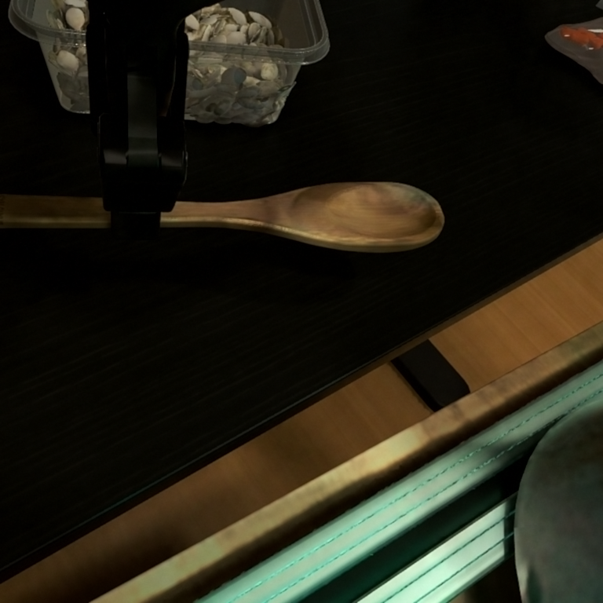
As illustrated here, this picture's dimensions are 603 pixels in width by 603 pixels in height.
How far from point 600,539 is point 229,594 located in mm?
101

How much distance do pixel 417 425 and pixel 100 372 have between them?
0.15 meters

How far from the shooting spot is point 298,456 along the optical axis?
1076 mm

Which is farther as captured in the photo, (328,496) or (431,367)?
(431,367)

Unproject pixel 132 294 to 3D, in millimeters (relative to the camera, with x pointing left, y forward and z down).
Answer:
(88, 349, -3)

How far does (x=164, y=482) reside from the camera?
0.30 m

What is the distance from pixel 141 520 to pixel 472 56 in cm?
75.9

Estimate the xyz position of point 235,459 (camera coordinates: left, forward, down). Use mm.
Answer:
(104, 1050, 249)

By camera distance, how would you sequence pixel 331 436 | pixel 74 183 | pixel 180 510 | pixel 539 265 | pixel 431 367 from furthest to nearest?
pixel 431 367
pixel 331 436
pixel 180 510
pixel 539 265
pixel 74 183

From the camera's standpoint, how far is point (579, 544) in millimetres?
181

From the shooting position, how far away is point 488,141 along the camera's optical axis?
49.6cm

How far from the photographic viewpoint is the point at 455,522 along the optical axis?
0.720 ft

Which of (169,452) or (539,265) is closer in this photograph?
(169,452)

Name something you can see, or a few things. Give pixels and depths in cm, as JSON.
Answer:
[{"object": "wooden spoon", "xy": [348, 211], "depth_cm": 34.7}]

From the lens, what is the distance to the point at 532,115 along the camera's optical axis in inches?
20.84

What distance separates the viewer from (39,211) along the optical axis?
0.989 feet

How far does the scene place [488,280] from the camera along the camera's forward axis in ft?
1.34

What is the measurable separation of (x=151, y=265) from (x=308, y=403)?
113 mm
